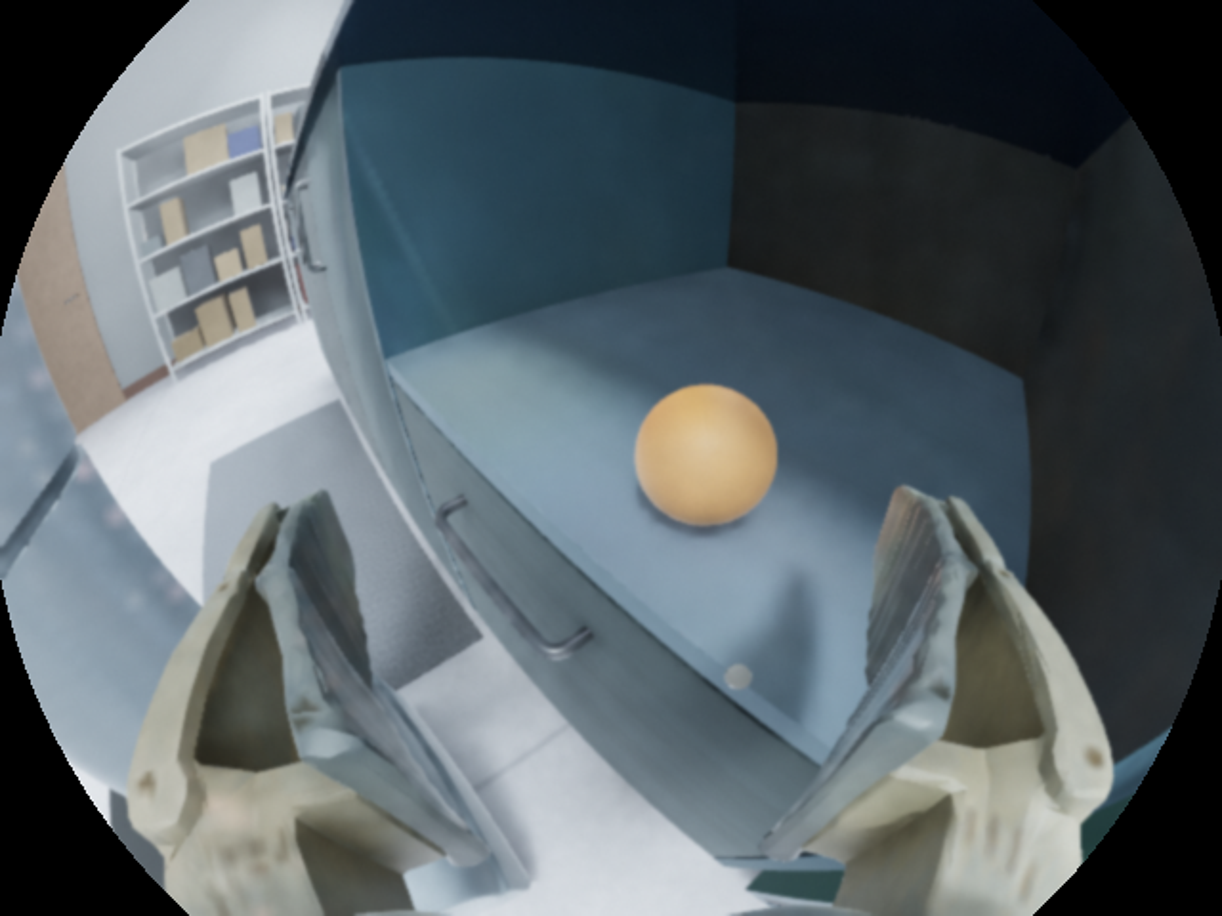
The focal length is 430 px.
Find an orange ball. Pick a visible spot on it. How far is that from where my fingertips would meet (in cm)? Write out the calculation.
Where the fingertips would meet: at (607, 506), depth: about 10.7 cm
Orange ball: at (728, 464), depth: about 16.7 cm
Ahead = object depth - fingertip depth = 16.7 - 10.7 = 6.0 cm
Right of the fingertips: about 4.8 cm
Down from the fingertips: about -1.0 cm
Total distance = sqrt(ahead^2 + right^2 + down^2) = sqrt(6.0^2 + 4.8^2 + (-1.0)^2) = 7.7 cm
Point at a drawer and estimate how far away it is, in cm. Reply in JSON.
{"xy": [518, 581], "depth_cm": 32.0}
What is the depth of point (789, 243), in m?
0.579
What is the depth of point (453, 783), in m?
0.401
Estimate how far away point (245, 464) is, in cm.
113.2
